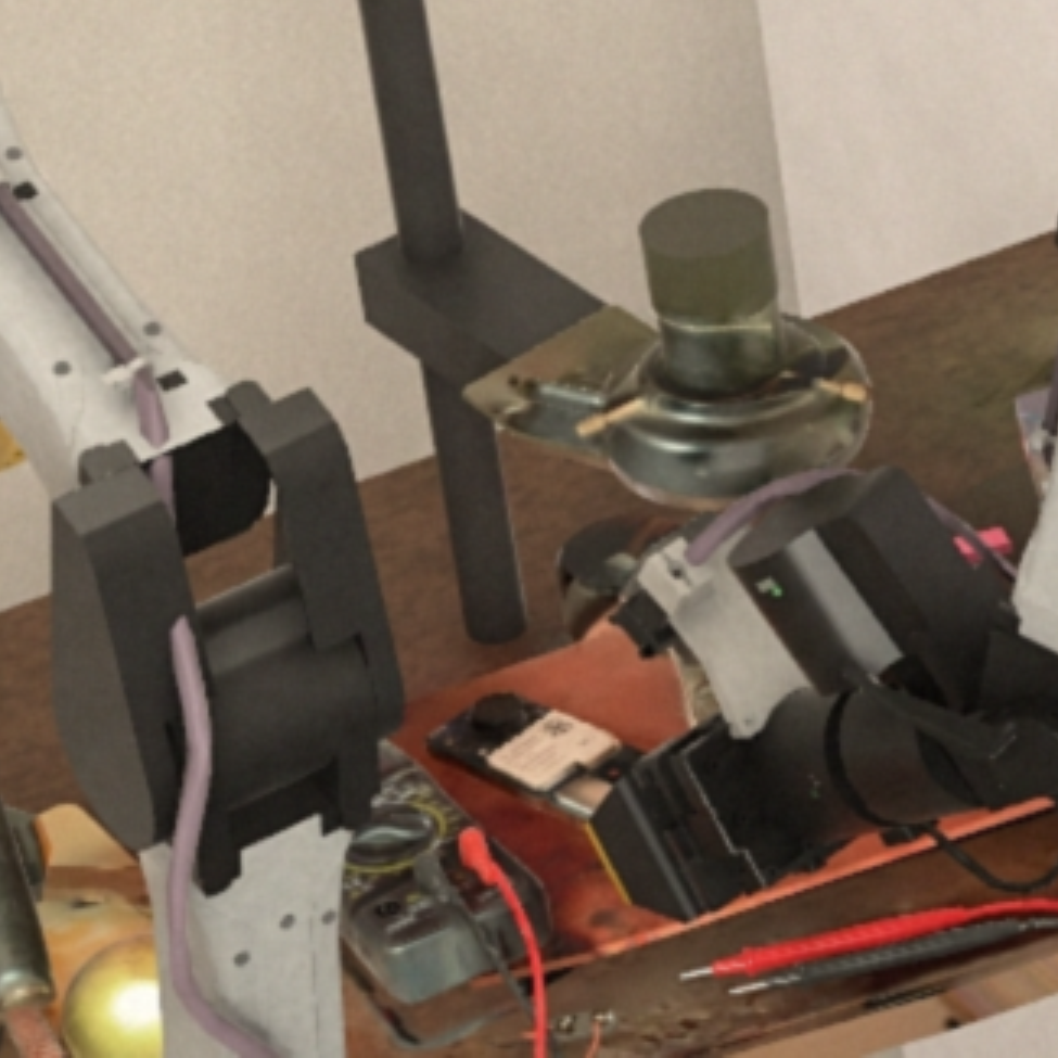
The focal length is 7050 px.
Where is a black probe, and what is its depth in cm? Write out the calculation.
Position in the image: (874, 955)
Opposite edges: (729, 990), (1018, 929)
Apparent size = sqrt((1018 - 729)**2 + (990 - 929)**2) = 295 px
Actual size ~ 11.1 cm
Depth = focal length * actual size / apparent size = 7050 * 11.1 / 295 = 265.3 cm
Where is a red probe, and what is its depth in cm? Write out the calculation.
Position in the image: (795, 955)
Opposite edges: (680, 975), (966, 917)
Apparent size = sqrt((966 - 680)**2 + (975 - 917)**2) = 292 px
Actual size ~ 11.1 cm
Depth = focal length * actual size / apparent size = 7050 * 11.1 / 292 = 268.0 cm
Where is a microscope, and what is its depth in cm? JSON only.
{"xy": [597, 398], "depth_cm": 264.1}
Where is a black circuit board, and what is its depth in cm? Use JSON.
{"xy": [529, 769], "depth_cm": 272.9}
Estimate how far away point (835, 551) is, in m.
2.493
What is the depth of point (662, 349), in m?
2.630
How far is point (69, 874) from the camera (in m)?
2.732
